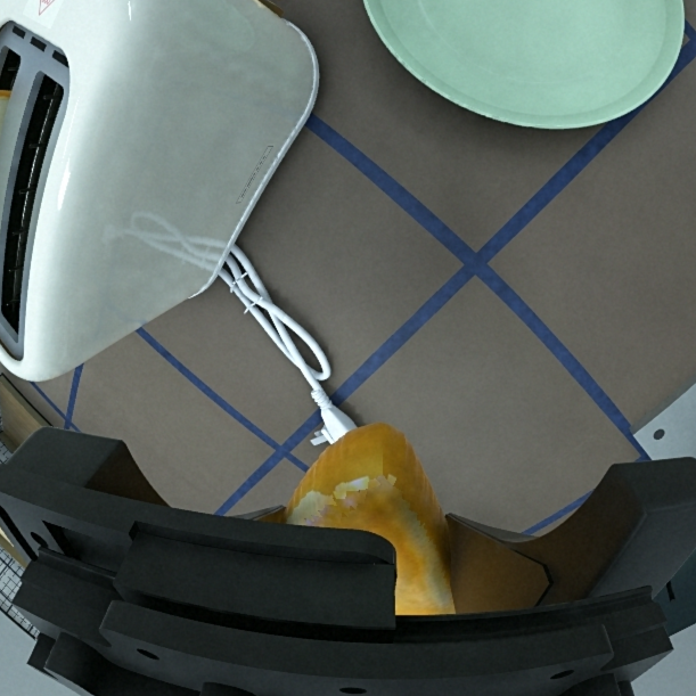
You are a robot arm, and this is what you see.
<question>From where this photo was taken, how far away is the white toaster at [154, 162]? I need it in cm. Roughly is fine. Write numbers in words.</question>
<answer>fourteen centimetres</answer>
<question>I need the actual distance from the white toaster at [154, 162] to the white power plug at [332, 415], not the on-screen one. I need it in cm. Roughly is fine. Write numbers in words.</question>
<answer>twenty-three centimetres</answer>
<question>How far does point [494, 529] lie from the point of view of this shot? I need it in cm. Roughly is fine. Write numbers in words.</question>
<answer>eleven centimetres</answer>
